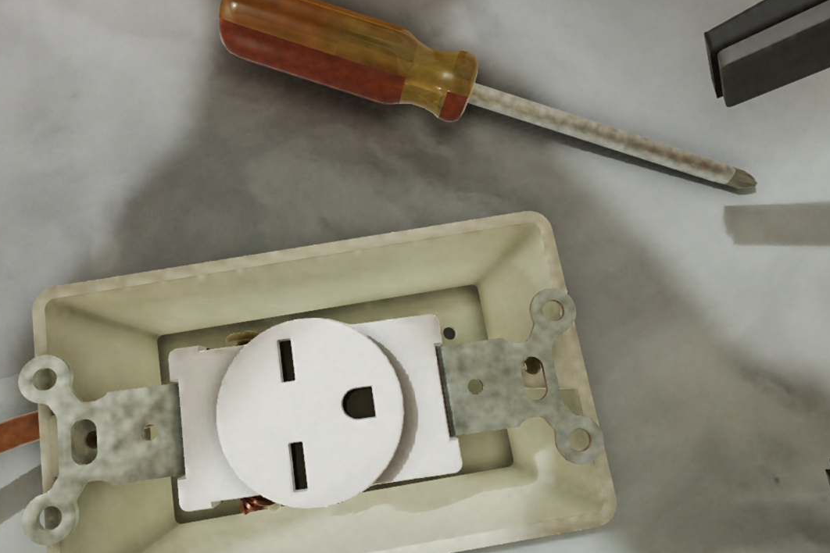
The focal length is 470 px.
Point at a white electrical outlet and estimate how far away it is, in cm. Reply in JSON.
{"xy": [299, 383], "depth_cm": 8.0}
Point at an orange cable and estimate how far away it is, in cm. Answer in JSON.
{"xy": [19, 427], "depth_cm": 11.2}
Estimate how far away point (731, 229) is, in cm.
14.4
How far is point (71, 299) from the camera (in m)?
0.093
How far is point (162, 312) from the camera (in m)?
0.112
